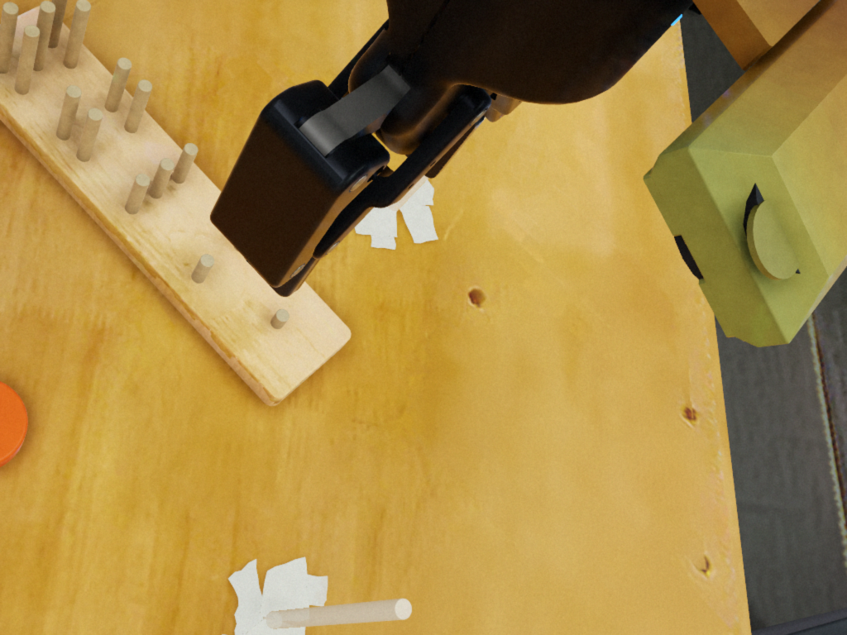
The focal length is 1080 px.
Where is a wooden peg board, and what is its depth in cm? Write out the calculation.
Position in the image: (124, 166)
Edge pixels: (2, 8), (301, 383)
Size in the image = √((301 - 2)² + (383 - 8)²) = 480 px
Actual size ≈ 20.0 cm
Depth = focal length × actual size / size in the image = 1080 × 20.0 / 480 = 45.0 cm
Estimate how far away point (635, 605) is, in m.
0.514
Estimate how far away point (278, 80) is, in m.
0.552
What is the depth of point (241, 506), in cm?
45.4
